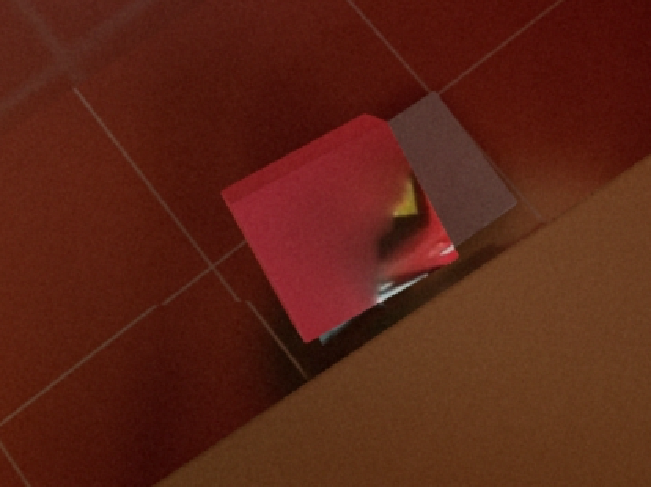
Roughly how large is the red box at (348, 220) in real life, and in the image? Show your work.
Actual size ≈ 17.5 cm
Edges: (261, 268), (418, 182)
Size in the image = √((418 − 261)² + (268 − 182)²) = 179 px
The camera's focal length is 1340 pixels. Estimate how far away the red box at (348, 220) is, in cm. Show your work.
Depth = focal length × actual size ÷ size in the image = 1340 × 17.5 ÷ 179 = 131.0 cm
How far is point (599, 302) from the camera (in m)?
0.659
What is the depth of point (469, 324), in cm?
66.6
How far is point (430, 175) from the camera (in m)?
1.419
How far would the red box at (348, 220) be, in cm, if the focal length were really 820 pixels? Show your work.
Depth = focal length × actual size ÷ size in the image = 820 × 17.5 ÷ 179 = 80.2 cm
